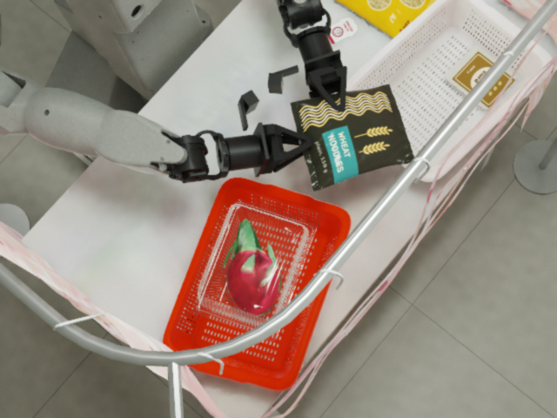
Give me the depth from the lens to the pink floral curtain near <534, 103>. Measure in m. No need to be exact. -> 1.9
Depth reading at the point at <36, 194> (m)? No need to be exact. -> 2.6
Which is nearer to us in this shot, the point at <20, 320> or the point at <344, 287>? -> point at <344, 287>
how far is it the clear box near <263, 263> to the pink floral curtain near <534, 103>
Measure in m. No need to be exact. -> 0.7
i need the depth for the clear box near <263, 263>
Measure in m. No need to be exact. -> 1.6
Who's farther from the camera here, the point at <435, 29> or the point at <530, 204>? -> point at <530, 204>
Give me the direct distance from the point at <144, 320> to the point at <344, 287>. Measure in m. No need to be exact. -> 0.4
